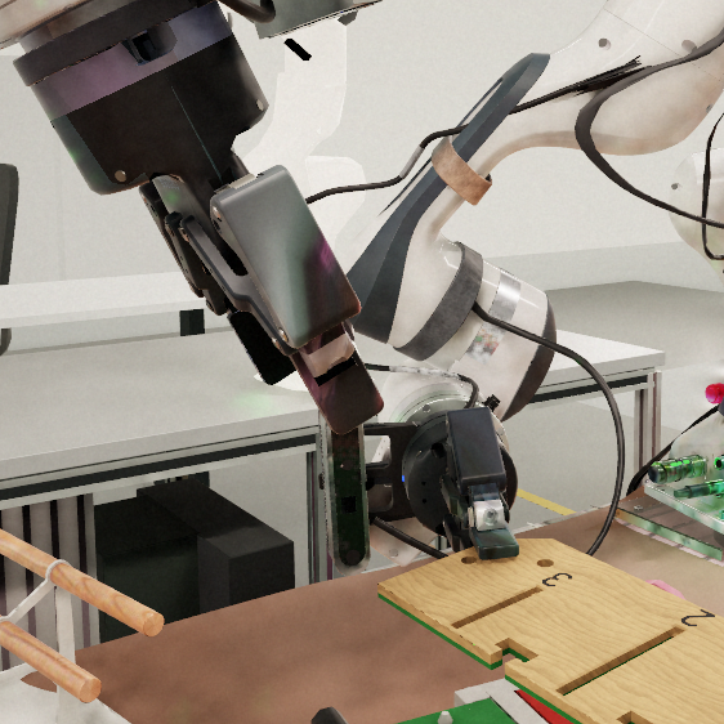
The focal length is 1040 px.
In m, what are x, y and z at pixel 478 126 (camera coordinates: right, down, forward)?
(0.085, -0.172, 0.745)

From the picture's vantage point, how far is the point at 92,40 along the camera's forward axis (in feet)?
1.158

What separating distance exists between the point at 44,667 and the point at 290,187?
1.435ft

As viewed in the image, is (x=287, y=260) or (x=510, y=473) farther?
(x=510, y=473)

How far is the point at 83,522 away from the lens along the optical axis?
170.8cm

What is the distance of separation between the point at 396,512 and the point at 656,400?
4.817 ft

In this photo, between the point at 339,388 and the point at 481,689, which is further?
the point at 481,689

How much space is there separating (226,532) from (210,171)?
1.481 meters

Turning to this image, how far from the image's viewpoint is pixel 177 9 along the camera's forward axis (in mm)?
360

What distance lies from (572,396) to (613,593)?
58.24 inches

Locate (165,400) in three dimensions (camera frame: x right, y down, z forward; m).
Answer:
(-0.324, 0.059, 1.793)

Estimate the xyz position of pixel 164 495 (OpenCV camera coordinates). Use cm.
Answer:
(-36.1, 24.1, 200.3)

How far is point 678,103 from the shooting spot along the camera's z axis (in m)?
0.707

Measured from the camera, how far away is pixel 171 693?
0.845 m

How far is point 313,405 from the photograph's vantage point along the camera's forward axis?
1729 mm

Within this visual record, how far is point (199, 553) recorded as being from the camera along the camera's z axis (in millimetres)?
1803

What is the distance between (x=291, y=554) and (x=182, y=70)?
1.451 metres

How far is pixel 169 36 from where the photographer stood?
36.0cm

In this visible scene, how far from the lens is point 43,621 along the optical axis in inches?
67.02

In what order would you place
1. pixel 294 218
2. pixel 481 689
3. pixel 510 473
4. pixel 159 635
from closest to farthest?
pixel 294 218
pixel 481 689
pixel 510 473
pixel 159 635

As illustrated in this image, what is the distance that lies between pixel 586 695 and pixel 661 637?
0.207ft

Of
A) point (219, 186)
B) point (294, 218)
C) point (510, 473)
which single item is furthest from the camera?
point (510, 473)

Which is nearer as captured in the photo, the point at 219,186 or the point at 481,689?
the point at 219,186
